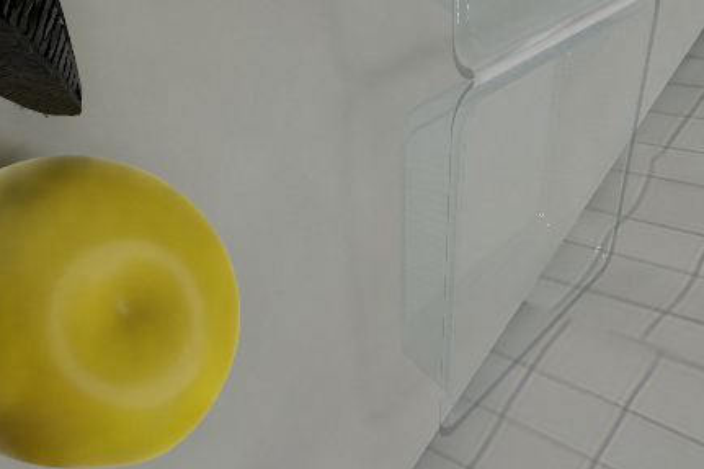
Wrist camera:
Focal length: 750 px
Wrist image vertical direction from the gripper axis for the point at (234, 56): up
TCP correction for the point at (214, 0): 19 millimeters right, 103 millimeters up
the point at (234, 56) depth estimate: 259 millimeters
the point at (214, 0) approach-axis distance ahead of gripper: 46 millimeters
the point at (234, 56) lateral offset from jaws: 22 millimeters right
